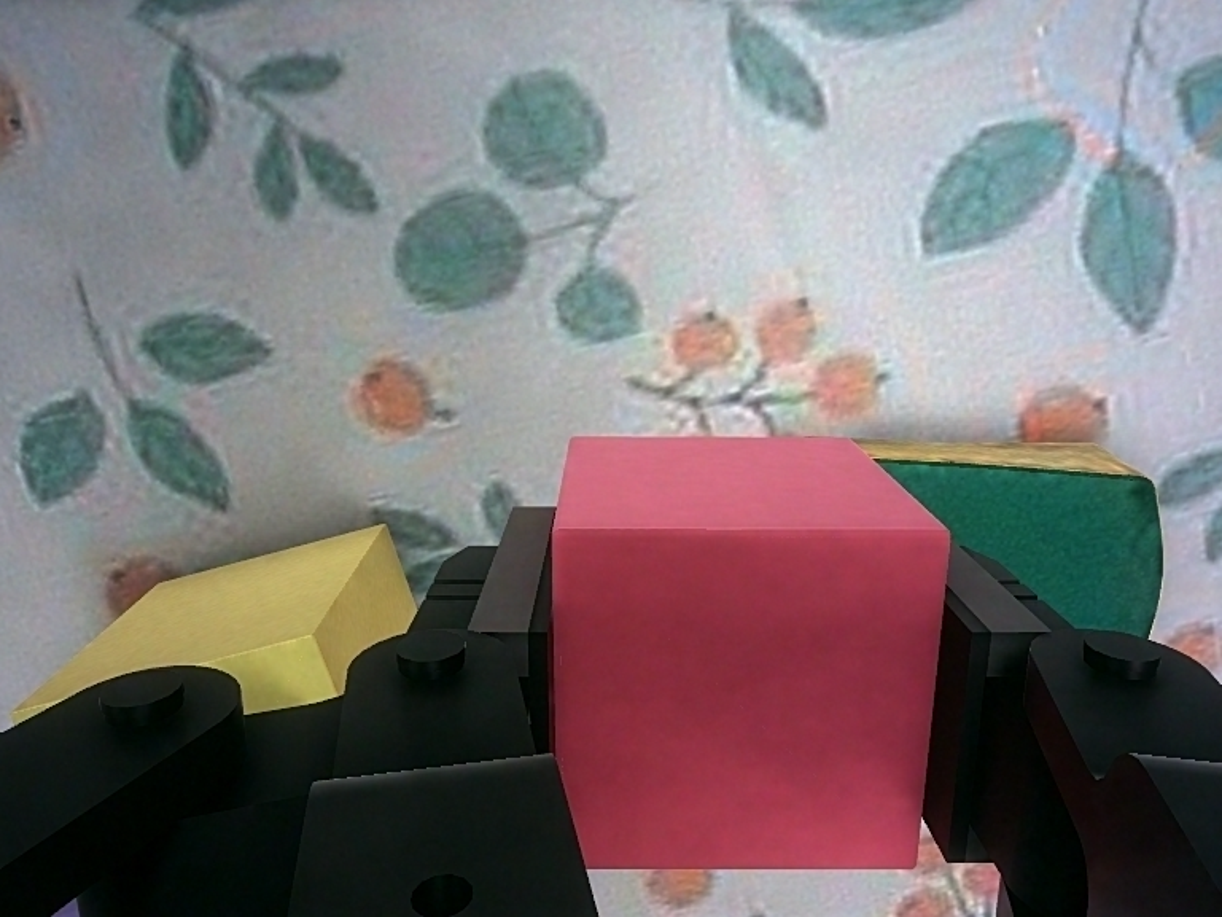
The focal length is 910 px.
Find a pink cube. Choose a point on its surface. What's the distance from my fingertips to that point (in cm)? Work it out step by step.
Where the fingertips would meet: at (713, 602), depth: about 10.6 cm
Pink cube: at (724, 669), depth: about 8.1 cm
Forward = object depth - fingertip depth = 8.1 - 10.6 = -2.5 cm
Right of the fingertips: about -0.2 cm
Down from the fingertips: about 0.2 cm
Total distance = sqrt(forward^2 + right^2 + down^2) = sqrt((-2.5)^2 + (-0.2)^2 + 0.2^2) = 2.5 cm
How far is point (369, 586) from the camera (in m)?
0.233
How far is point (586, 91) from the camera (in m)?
0.230
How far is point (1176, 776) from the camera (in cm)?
4.5
